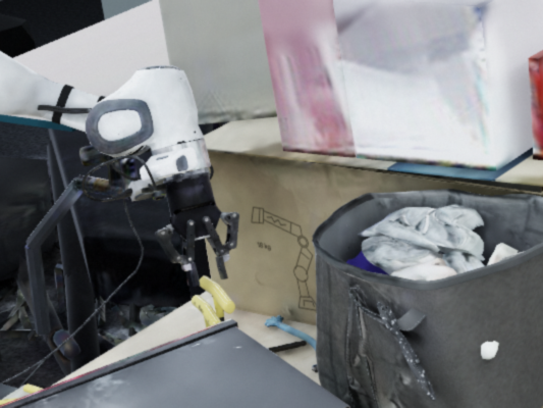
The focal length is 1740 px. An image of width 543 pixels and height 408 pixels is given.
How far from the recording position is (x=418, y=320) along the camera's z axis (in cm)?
250.2

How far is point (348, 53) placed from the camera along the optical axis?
2.824m

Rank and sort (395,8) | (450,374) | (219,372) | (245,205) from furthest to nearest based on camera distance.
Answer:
1. (245,205)
2. (395,8)
3. (450,374)
4. (219,372)

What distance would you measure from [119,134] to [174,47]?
0.485 m

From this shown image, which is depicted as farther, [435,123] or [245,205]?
[245,205]

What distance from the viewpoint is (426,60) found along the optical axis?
2730 millimetres

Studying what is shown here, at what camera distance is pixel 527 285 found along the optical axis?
100.39 inches

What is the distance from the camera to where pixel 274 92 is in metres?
2.963

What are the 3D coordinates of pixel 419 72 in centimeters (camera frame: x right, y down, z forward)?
(23.4, -20.7, 274.8)

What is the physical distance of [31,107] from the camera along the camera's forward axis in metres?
2.850

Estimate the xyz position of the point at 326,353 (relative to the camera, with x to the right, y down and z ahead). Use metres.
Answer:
(0.085, 0.231, 2.694)

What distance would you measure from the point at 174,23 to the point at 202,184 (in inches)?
20.08

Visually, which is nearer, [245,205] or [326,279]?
[326,279]

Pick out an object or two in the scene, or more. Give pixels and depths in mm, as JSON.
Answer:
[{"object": "thin blue rod", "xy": [284, 327], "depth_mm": 3098}, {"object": "grey cloth", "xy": [435, 228], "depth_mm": 2710}]

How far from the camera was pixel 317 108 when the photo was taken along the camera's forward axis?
9.566 ft

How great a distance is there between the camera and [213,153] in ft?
10.170

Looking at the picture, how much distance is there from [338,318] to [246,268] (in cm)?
55.2

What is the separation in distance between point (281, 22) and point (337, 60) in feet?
0.398
